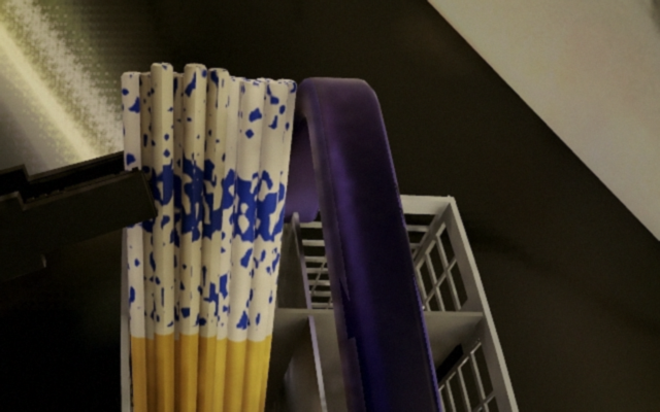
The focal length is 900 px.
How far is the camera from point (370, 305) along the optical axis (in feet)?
0.757

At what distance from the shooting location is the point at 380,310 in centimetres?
23.0

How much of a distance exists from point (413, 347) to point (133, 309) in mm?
124

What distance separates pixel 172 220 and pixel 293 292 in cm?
7.9

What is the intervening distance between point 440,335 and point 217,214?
0.372 feet

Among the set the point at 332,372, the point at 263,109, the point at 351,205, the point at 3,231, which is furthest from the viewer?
the point at 332,372

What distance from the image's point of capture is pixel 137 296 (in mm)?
311

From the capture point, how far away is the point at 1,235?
277 millimetres

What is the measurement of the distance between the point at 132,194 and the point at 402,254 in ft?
0.309

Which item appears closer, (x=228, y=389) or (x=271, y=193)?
(x=271, y=193)

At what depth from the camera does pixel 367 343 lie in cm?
22.5

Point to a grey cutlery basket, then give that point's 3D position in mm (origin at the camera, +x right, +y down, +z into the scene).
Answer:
(334, 363), at (2, 65, 371)

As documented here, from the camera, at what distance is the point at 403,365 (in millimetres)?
224

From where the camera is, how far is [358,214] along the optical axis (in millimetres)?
246

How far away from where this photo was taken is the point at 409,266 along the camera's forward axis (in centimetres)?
24.0

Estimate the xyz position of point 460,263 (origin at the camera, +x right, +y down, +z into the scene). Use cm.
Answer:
(5.3, 2.3, 36.8)

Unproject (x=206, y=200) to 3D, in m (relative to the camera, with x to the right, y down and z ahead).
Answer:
(-0.040, -0.002, 0.294)

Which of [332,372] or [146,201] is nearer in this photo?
[146,201]
